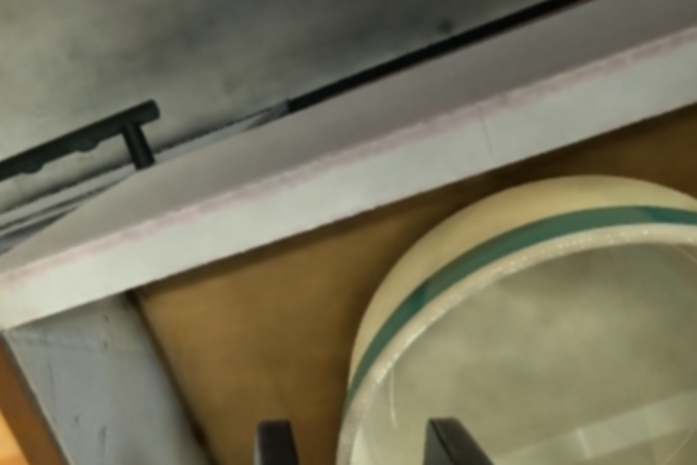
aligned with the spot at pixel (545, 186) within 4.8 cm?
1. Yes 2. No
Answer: 2
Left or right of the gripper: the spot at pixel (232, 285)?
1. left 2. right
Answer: 1
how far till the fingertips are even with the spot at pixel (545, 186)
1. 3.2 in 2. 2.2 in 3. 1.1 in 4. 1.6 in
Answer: 4
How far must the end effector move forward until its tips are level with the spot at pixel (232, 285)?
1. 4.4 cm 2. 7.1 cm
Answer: 2
